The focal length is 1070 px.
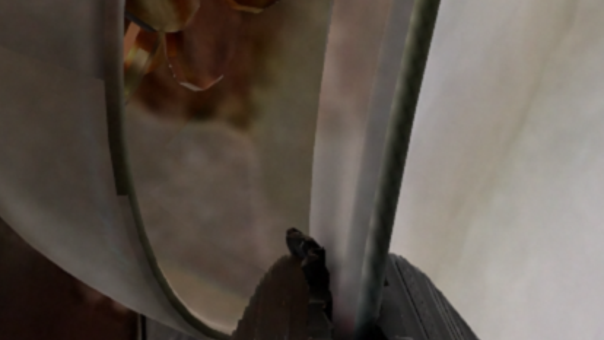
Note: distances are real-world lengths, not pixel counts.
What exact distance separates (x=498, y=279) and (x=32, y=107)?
0.105 meters

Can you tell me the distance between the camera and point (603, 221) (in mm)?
230

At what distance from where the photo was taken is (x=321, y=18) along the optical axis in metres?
0.245

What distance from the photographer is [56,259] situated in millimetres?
156

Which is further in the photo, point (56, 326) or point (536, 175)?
point (56, 326)

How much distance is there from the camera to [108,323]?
0.865 feet

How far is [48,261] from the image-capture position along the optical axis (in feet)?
0.764

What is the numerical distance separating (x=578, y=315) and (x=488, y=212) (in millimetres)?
42

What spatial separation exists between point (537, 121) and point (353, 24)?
0.132 metres

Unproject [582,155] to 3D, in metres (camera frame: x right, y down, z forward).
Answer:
(0.058, -0.003, 0.224)

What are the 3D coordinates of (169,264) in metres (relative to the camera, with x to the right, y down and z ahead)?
(-0.024, 0.017, 0.197)

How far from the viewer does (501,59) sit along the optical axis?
17.8 centimetres

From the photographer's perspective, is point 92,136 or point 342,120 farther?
point 92,136

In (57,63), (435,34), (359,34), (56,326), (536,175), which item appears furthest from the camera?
(56,326)

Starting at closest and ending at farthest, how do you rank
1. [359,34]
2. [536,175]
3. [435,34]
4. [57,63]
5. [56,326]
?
1. [359,34]
2. [57,63]
3. [435,34]
4. [536,175]
5. [56,326]

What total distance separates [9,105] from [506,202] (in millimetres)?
107

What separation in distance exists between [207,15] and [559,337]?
0.095m

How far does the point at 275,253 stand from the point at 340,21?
0.124 meters

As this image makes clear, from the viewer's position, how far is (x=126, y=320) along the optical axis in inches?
10.67

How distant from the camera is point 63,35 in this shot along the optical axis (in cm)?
11.9

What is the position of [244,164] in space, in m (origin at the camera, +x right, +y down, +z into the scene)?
(-0.012, -0.001, 0.230)

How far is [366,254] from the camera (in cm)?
7.4
